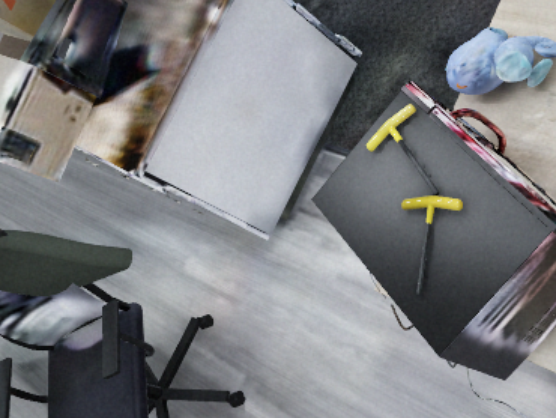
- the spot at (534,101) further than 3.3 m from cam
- No
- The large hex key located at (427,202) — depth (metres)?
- About 1.60 m
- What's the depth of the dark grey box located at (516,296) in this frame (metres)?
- About 1.51 m
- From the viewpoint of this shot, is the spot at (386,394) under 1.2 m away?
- No
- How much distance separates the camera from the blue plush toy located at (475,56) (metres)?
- About 1.87 m
